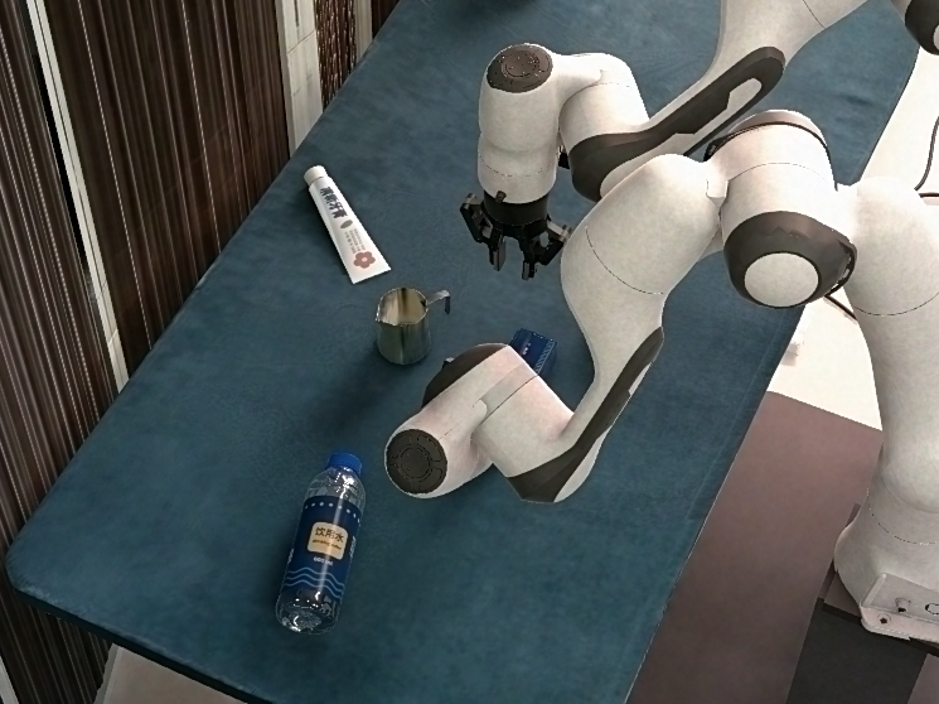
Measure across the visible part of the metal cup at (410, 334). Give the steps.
True size ~ 9.2 cm
Opposite edges: (409, 363), (414, 290)
Size in pixels = sqrt((414 - 409)**2 + (363 - 290)**2) = 73 px
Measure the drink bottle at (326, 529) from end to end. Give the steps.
True size ~ 19.5 cm
Opposite edges: (301, 633), (342, 465)
Size in pixels = sqrt((342 - 301)**2 + (633 - 465)**2) = 173 px
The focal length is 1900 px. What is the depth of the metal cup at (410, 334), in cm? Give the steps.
Depth = focal length * true size / size in pixels = 1900 * 9.2 / 73 = 239.5 cm
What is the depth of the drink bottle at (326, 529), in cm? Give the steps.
Depth = focal length * true size / size in pixels = 1900 * 19.5 / 173 = 214.2 cm
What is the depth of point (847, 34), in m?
2.817
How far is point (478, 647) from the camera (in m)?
2.135
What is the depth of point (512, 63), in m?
2.017
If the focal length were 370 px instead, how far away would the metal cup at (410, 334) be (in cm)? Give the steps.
Depth = focal length * true size / size in pixels = 370 * 9.2 / 73 = 46.6 cm
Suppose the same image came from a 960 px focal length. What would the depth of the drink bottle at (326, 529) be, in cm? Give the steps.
Depth = focal length * true size / size in pixels = 960 * 19.5 / 173 = 108.2 cm
